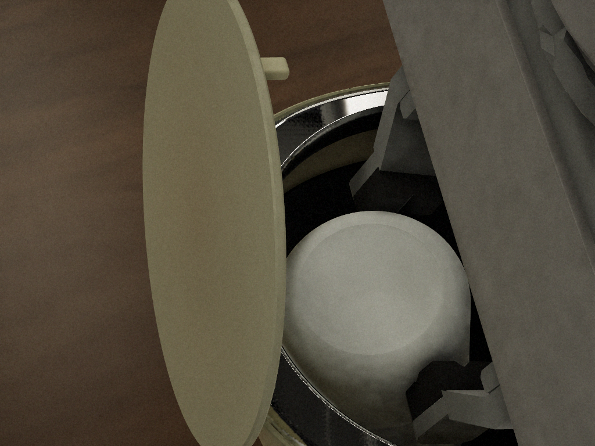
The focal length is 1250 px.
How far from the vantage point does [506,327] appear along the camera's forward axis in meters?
0.262

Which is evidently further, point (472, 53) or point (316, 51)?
point (316, 51)

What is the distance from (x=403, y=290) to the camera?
31.5cm

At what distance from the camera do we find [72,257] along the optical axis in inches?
19.44

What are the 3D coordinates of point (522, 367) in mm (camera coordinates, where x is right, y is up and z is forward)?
(46, -30, 257)

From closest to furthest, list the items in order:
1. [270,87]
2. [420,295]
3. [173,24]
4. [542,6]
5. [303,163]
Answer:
[542,6]
[173,24]
[420,295]
[303,163]
[270,87]

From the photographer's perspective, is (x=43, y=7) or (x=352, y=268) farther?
(x=43, y=7)

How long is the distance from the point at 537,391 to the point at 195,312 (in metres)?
0.073

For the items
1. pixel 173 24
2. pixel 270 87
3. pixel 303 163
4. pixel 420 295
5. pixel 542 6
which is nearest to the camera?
pixel 542 6

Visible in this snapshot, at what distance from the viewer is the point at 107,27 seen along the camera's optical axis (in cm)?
54.9

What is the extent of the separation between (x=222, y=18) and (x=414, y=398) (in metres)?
0.118

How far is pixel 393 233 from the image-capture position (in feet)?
1.058

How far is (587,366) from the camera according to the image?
241 mm

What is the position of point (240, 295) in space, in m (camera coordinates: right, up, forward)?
(-0.011, -0.014, 0.236)

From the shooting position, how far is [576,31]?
0.702 feet

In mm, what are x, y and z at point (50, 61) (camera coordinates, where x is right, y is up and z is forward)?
(-107, 70, 542)

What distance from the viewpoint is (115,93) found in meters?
0.531

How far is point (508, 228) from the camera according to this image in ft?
0.869

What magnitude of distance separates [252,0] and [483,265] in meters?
0.305

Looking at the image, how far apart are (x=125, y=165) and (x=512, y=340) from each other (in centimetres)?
28.2

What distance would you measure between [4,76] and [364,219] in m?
0.266

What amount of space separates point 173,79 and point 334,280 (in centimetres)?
7.5

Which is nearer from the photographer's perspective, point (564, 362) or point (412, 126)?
point (564, 362)
